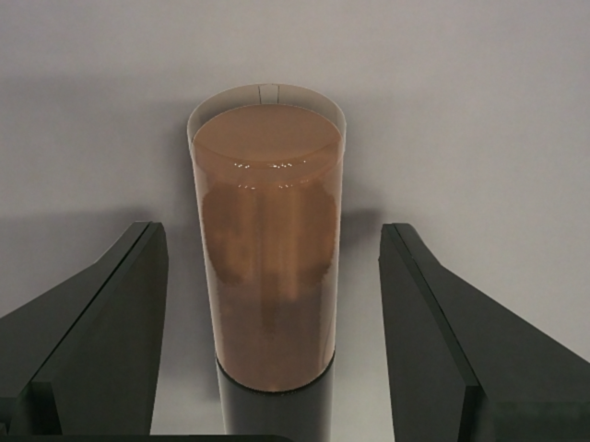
gripper lateral delta to the surface at x=447, y=219 = Right: 4 cm.
the surface at x=544, y=212 left-right offset relative to the gripper = Right: 7 cm.
sideways offset of the surface at x=62, y=247 from fingertips = Left: 6 cm.
